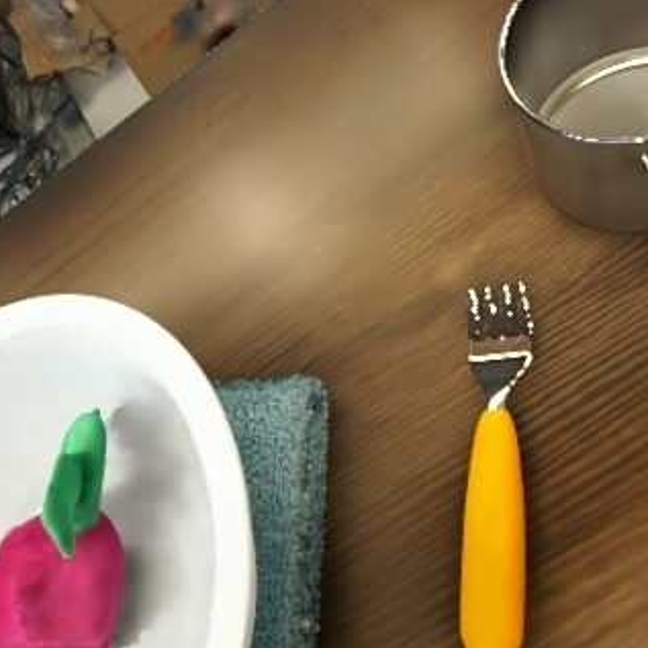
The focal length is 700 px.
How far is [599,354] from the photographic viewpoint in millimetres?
268

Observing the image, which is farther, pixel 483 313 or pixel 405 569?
pixel 483 313

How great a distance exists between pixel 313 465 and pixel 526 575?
0.09 m

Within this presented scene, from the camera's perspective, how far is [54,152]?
1617 millimetres

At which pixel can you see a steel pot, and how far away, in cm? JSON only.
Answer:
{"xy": [632, 25], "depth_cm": 29.8}

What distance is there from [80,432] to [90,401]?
6.1 cm

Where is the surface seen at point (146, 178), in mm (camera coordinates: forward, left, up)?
(407, 101, 81)

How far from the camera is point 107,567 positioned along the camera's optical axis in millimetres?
242

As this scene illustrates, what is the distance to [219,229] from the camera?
370 mm

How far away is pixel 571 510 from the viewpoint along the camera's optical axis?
0.25 metres

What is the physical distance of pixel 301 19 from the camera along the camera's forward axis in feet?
1.34

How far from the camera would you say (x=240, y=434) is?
285mm

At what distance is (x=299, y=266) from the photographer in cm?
34.0

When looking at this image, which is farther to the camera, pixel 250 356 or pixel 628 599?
pixel 250 356

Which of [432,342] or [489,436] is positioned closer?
[489,436]

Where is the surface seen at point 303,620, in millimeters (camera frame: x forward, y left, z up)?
(246, 7, -106)

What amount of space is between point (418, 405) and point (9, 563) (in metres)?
0.16

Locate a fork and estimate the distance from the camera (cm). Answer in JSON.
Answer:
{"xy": [495, 610], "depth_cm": 22.8}

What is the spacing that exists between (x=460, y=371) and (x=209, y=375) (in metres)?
0.12
